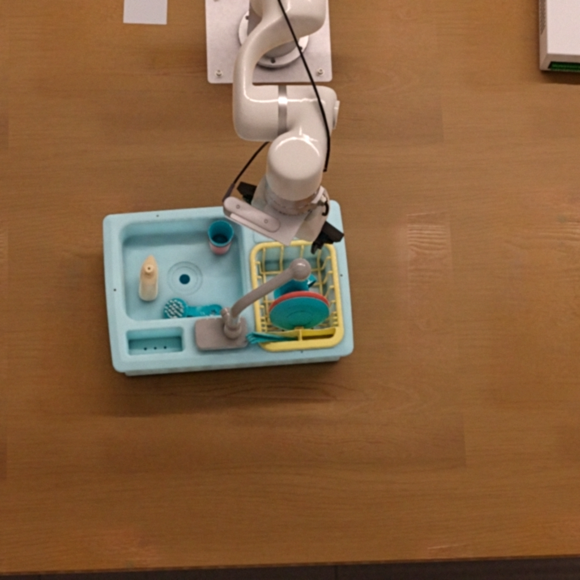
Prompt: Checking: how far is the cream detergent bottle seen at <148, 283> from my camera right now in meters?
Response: 3.01

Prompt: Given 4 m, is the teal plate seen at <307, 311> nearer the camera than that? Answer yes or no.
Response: yes

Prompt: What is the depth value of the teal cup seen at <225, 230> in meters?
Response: 3.08

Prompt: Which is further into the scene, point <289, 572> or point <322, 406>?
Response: point <289, 572>

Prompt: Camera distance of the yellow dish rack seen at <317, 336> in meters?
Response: 3.04

